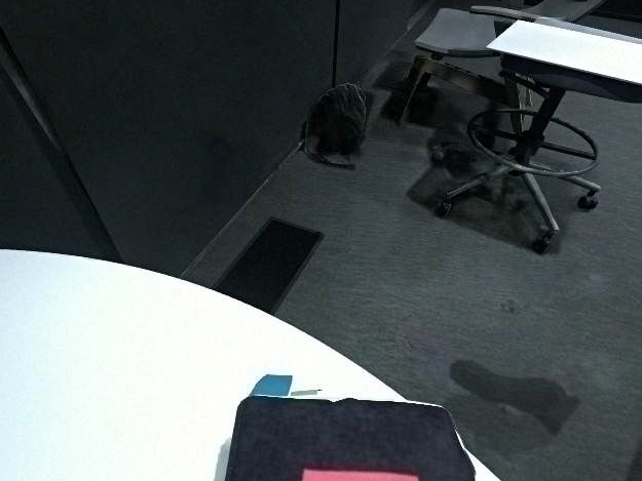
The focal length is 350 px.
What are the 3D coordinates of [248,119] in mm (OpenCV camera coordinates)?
(-256, -409, 1320)

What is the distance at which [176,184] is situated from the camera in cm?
105.2

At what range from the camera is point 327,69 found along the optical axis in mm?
1877

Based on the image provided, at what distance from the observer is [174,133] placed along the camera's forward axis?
1.00 metres

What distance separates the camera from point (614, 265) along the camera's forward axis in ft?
4.31

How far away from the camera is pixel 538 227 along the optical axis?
4.780 ft

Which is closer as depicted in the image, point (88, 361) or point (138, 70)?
point (88, 361)

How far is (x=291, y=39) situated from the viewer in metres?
1.46

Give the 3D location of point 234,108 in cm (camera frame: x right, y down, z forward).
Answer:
(-28.1, -41.5, 122.8)

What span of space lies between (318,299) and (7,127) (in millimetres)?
835

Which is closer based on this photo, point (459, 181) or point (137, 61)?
point (137, 61)

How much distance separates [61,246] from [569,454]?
1.33 meters

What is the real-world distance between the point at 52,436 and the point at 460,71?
6.501 feet

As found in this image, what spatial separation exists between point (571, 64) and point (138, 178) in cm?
125.4

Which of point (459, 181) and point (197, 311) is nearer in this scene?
point (197, 311)

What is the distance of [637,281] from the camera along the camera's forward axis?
49.45 inches

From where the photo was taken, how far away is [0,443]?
0.602 feet
